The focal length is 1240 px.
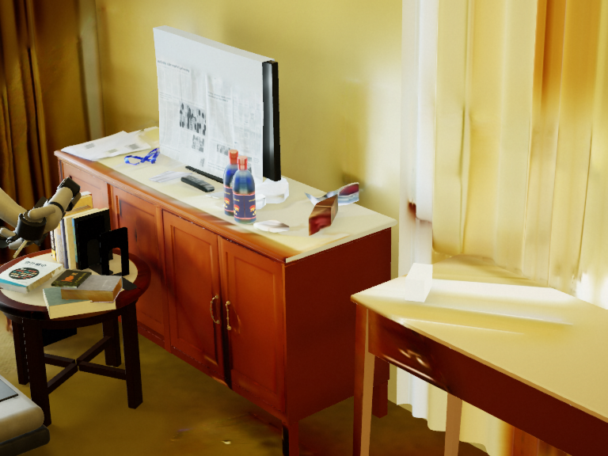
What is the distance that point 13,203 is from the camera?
12.935 ft

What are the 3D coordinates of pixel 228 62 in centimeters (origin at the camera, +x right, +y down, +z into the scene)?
(-27.9, -60.9, 455.5)

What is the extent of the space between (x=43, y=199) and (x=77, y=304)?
0.387 metres

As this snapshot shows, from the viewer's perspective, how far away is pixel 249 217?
430.8cm

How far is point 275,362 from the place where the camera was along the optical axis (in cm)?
426.3

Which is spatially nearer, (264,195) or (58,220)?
(58,220)

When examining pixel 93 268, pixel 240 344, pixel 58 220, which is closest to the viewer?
pixel 58 220

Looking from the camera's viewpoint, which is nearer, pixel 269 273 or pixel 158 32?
pixel 269 273

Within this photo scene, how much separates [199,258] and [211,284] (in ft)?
0.355

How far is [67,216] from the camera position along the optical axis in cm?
464.2

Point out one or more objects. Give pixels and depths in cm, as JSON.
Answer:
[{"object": "white box", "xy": [420, 279], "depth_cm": 374.4}, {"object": "large flat rectangular panel", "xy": [201, 68], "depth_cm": 470.3}, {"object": "reddish-brown wooden cabinet", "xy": [203, 313], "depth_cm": 456.1}, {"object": "small dark green book", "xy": [69, 281], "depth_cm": 439.8}, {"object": "black bookend", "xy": [116, 239], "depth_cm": 456.6}]

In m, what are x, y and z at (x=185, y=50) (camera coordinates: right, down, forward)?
(-0.456, -0.684, 4.755)

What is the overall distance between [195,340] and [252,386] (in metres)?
0.358

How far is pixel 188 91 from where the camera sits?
4814mm

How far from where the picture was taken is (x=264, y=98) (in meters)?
4.471

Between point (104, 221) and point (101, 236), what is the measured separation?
0.195 metres

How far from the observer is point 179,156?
194.00 inches

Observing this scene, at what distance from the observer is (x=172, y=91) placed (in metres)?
4.910
